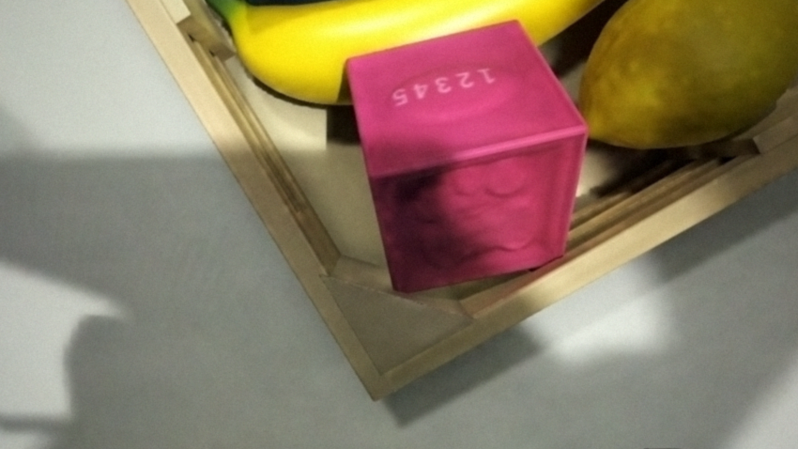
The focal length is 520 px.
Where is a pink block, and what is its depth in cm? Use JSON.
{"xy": [491, 156], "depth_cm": 12.6}
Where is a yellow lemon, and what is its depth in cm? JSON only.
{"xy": [698, 83], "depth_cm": 14.1}
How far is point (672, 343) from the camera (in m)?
0.208
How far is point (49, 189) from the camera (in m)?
0.208
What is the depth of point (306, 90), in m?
0.172
